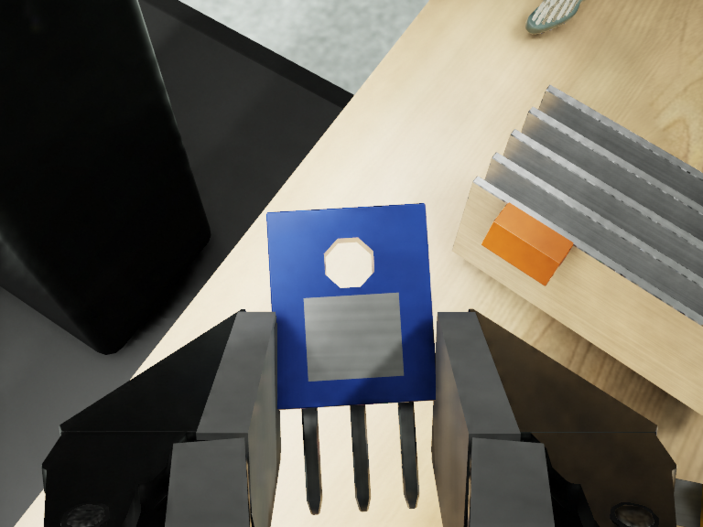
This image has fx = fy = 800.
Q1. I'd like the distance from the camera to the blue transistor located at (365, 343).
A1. 0.129m

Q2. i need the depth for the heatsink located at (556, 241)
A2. 0.245m

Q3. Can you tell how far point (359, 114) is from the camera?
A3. 0.341m

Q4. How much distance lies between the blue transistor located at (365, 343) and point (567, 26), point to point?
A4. 0.281m

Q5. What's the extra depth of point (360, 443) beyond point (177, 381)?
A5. 0.026m

